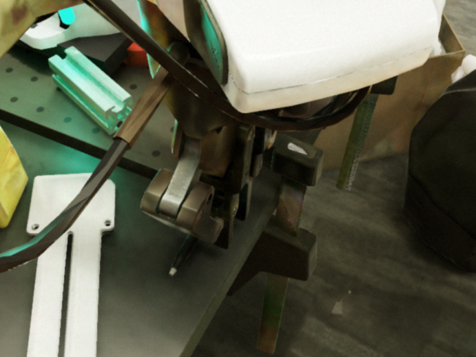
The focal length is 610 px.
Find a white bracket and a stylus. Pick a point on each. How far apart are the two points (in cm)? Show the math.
White bracket: at (78, 344), depth ≈ 35.6 cm
Stylus: at (184, 256), depth ≈ 38.4 cm
Difference in the image plane ≈ 8.0 cm
Depth difference = 38.4 - 35.6 = 2.8 cm
Straight-line distance = √(difference in the image plane² + depth difference²) = √(8.0² + 2.8²) = 8.5 cm
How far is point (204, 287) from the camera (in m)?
0.377
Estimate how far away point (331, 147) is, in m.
1.344
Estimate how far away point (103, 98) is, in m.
0.425
